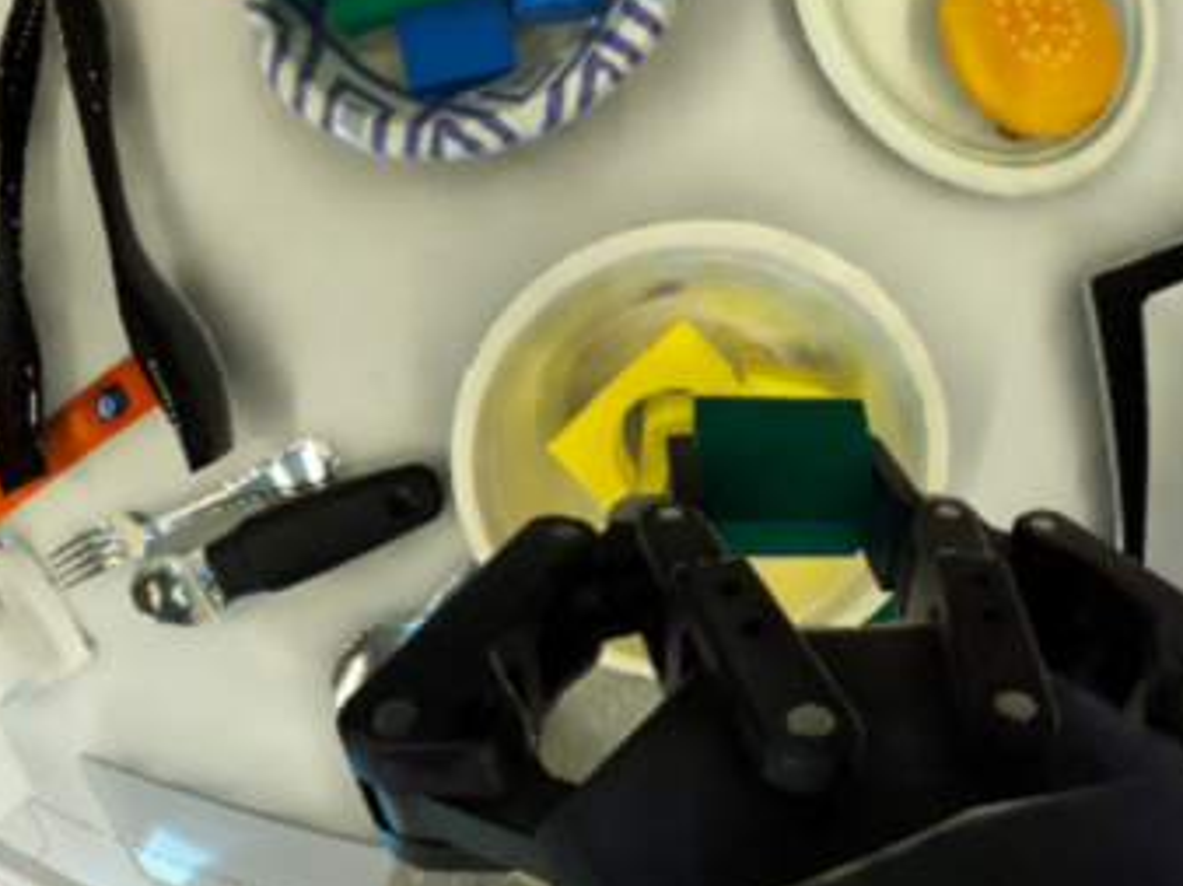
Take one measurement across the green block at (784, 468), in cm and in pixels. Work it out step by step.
Real size ≈ 3.7 cm
Opposite edges: (784, 396), (784, 556)
Apparent size = 556 - 396 = 160 px
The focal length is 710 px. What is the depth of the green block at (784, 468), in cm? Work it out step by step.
Distance from the camera = focal length * real size / apparent size = 710 * 3.7 / 160 = 16.4 cm
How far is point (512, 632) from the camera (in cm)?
9.6
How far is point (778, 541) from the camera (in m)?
0.16
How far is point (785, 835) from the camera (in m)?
0.06
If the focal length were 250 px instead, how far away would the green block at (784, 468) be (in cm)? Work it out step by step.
Distance from the camera = focal length * real size / apparent size = 250 * 3.7 / 160 = 5.8 cm
